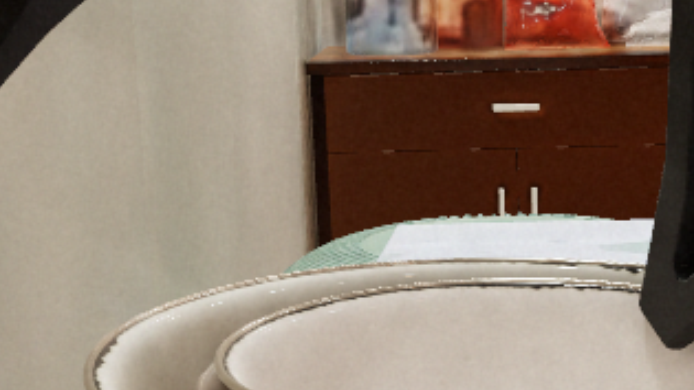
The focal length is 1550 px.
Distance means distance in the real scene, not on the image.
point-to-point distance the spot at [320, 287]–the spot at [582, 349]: 6.4cm
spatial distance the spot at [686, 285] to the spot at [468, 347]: 5.6cm
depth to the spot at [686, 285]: 31.3cm
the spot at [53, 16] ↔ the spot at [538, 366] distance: 18.8cm
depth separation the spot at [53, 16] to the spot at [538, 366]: 16.2cm
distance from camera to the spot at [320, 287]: 36.2cm
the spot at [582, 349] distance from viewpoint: 34.0cm
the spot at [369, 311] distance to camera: 34.0cm
